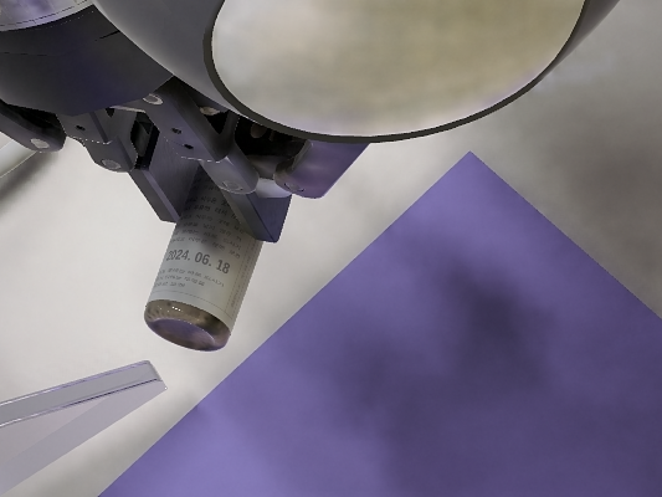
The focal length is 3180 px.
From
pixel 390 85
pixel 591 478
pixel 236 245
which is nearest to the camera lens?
pixel 390 85

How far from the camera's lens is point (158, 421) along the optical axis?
3.155 ft

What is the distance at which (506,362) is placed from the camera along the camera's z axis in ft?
3.121

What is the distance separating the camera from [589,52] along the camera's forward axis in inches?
39.13

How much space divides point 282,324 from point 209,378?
1.09 inches

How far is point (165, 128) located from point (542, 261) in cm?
21.6

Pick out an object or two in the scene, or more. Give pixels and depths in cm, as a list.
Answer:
- clear divider panel (21, 437): 91.6 cm
- small bottle (225, 257): 84.3 cm

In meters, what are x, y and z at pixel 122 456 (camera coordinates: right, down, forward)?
(-0.063, 0.063, 0.958)

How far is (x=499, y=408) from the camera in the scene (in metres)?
0.946

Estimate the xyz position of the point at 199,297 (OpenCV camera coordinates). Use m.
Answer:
(-0.035, 0.013, 0.838)

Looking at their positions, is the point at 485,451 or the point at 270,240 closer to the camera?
the point at 270,240

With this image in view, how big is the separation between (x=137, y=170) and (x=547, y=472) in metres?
0.178

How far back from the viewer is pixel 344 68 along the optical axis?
0.536 m

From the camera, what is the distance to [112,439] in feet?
3.153

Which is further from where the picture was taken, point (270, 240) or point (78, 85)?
point (270, 240)

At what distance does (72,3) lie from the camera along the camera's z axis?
67.4 centimetres

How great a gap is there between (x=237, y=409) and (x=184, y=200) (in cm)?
11.9

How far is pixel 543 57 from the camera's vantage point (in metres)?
0.551
